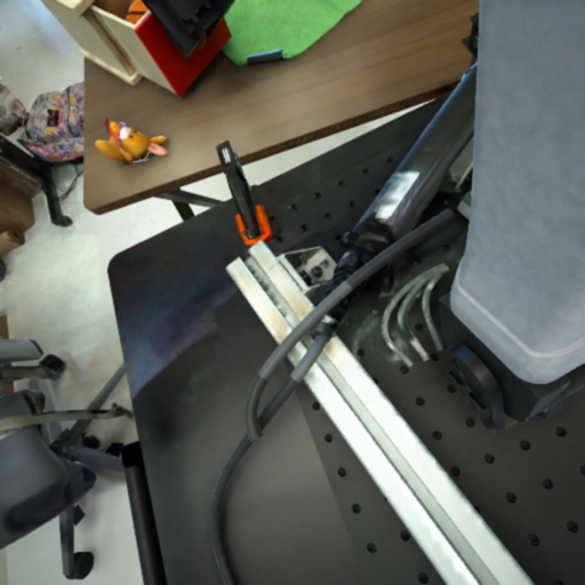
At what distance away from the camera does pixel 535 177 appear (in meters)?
0.084

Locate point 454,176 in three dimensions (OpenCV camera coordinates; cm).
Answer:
(12.2, -8.8, 24.5)

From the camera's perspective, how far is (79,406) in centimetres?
118.2

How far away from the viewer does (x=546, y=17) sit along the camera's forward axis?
61mm

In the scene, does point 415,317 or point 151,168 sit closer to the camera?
point 415,317

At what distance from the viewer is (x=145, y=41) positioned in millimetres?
377

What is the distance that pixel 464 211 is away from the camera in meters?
0.269

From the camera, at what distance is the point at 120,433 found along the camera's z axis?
1.114 metres

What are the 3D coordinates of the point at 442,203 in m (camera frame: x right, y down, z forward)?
(0.132, -0.078, 0.285)

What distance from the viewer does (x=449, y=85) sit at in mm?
368

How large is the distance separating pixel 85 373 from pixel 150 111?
1098 mm

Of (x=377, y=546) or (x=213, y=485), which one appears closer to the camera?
(x=377, y=546)

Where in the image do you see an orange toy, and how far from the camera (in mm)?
(115,147), 421 mm

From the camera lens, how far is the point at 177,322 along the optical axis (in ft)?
1.072

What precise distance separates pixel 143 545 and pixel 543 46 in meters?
0.331

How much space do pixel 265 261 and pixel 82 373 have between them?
126.7cm

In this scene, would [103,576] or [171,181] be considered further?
[103,576]

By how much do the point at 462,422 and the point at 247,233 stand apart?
234mm
